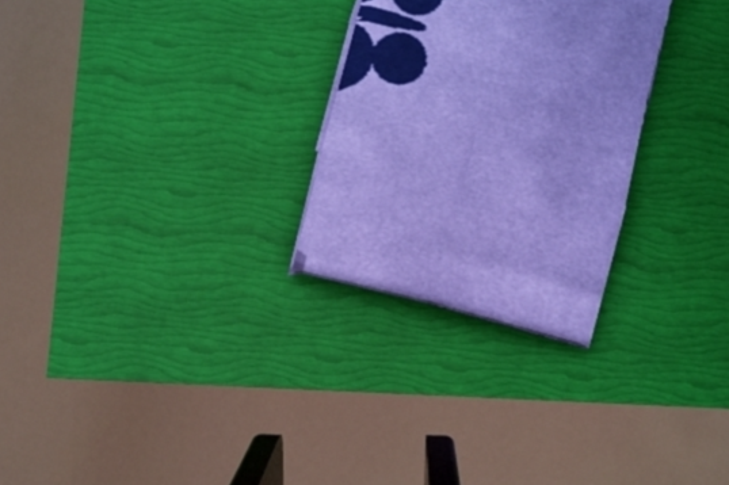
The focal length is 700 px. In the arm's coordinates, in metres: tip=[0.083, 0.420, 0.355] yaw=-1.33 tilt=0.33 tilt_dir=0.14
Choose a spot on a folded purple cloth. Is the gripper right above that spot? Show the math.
Folded purple cloth: at (550, 54)
Going straight down, the gripper lands at: (370, 402)
Offset right in the picture ~ 0.089 m
Offset up in the picture ~ 0.186 m
Picture right, in the arm's axes = (cos(yaw), sin(yaw)) = (cos(-1.33), sin(-1.33)) = (0.238, -0.971)
Picture up, in the arm's axes = (-sin(yaw), cos(yaw)) = (0.971, 0.238)
Move = offset right * picture right + offset up * picture up = 0.089 * (0.238, -0.971) + 0.186 * (0.971, 0.238) = (0.202, -0.042) m
Goal = tip + move = (0.083, 0.420) + (0.202, -0.042) = (0.285, 0.378) m
Length of the move = sqrt(0.202**2 + (-0.042)**2) = 0.206 m
Lined up (within 0.02 m)? 0.206 >= 0.02, so no
